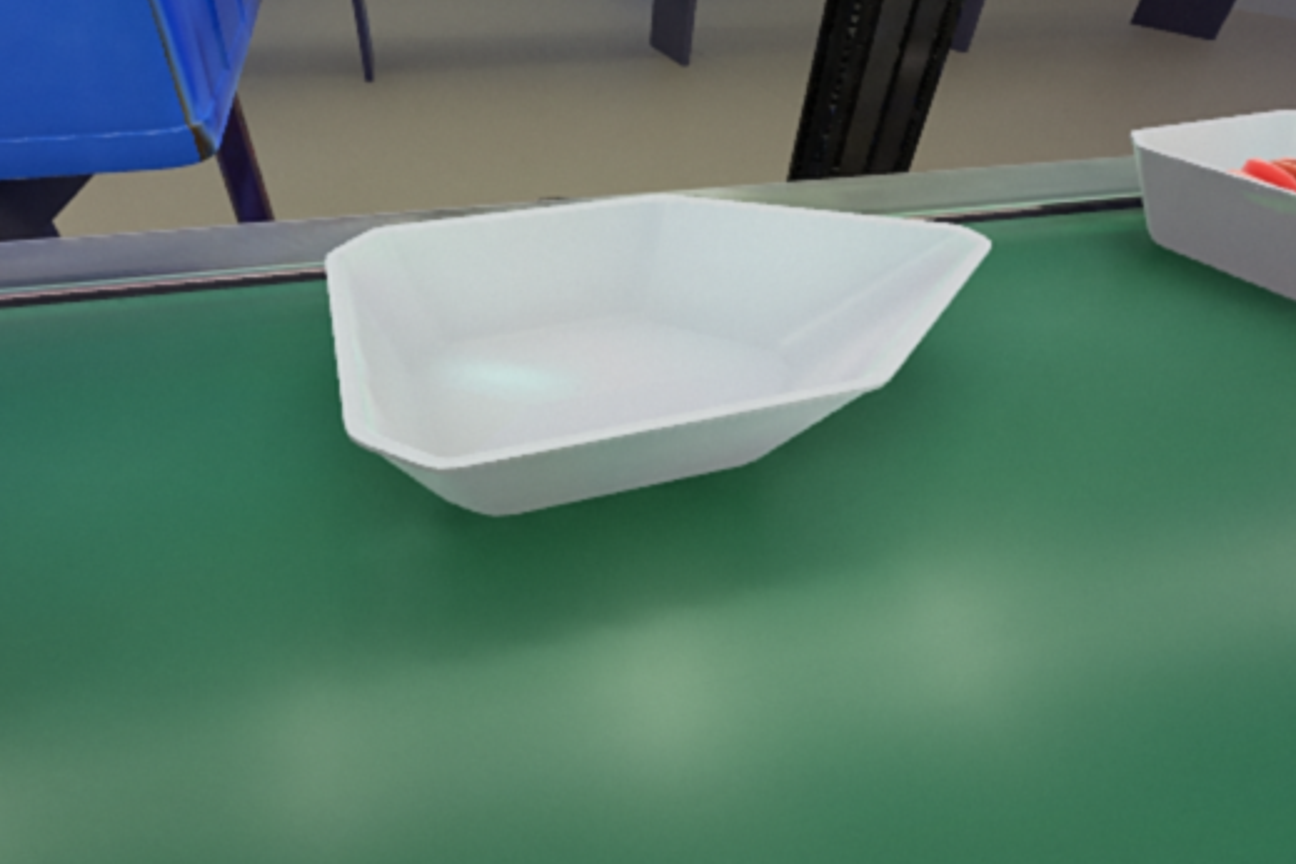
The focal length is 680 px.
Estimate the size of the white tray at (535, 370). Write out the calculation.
Real span ≈ 10.3 cm
Opposite edges: (340, 382), (943, 311)
Span in the image = √((943 − 340)² + (382 − 311)²) = 607 px
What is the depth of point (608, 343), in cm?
15.7
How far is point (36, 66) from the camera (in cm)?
23.4
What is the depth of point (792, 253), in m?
0.155
